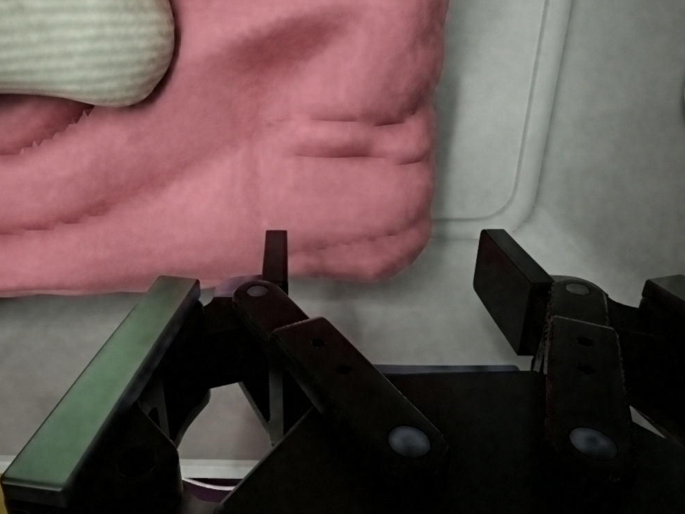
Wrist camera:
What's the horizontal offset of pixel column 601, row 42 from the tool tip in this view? right: 10.3 cm
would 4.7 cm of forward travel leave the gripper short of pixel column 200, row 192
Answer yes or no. no
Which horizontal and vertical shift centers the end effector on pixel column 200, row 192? left: 6.4 cm and up: 1.1 cm
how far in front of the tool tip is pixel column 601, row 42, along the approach 8.0 cm
